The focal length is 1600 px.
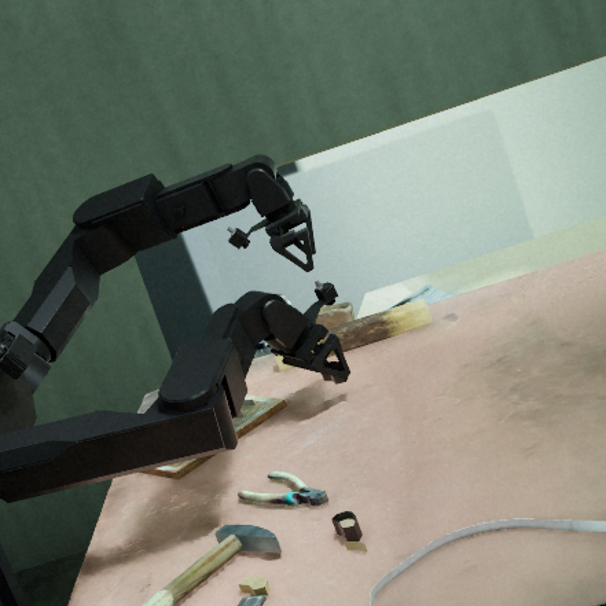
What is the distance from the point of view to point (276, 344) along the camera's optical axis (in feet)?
8.279

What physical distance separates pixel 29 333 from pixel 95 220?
260 millimetres

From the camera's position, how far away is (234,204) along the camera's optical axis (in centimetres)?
275.1

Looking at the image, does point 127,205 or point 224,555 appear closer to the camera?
point 224,555

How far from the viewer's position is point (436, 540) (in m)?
2.018

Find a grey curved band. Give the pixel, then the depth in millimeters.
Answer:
[397, 572], 1991 millimeters

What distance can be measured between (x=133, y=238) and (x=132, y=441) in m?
0.674

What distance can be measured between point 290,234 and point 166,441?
1.976 ft

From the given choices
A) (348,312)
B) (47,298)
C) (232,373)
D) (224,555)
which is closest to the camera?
(224,555)

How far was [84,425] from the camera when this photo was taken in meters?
2.257

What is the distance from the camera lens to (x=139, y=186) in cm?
281.4

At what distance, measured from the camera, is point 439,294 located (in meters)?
3.008

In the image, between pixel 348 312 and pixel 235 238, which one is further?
pixel 348 312

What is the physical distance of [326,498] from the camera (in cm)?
225.9

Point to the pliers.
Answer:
[309,495]

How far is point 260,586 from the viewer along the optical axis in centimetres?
206.9

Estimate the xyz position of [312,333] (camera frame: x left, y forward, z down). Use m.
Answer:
(-0.015, 2.537, 0.048)

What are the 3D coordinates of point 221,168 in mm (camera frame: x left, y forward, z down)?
(140, 2760, -232)

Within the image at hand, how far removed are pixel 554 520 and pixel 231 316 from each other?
0.692m
